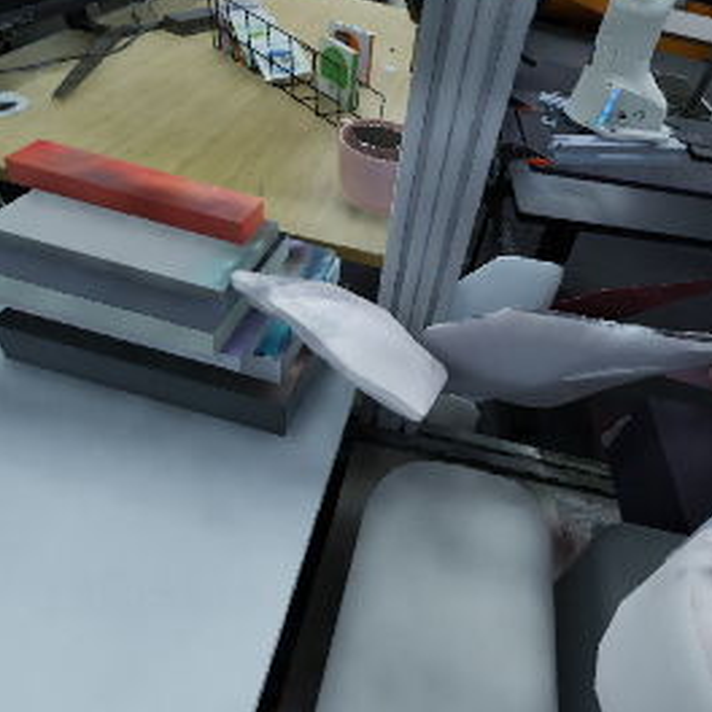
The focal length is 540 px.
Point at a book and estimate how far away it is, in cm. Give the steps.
Pixel: (109, 176)
Opposite edges: (8, 156), (261, 224)
Size in the image = √((261 - 8)² + (224 - 156)²) = 262 px
Actual size ≈ 22.2 cm
Distance = focal length × actual size / size in the image = 540 × 22.2 / 262 = 45.8 cm
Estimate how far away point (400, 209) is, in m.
0.51
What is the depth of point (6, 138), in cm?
70.9
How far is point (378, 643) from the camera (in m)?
0.38
